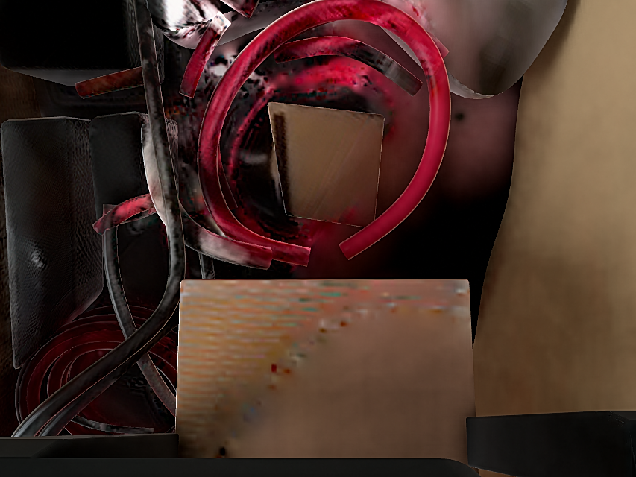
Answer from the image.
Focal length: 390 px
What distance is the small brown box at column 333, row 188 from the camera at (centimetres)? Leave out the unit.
12.8
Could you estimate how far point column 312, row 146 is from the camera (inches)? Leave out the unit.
4.9
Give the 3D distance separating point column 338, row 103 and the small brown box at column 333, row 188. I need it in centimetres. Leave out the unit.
5.0
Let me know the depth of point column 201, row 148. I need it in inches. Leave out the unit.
4.7
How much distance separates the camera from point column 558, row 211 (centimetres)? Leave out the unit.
13.2
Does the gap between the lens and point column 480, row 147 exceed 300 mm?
no
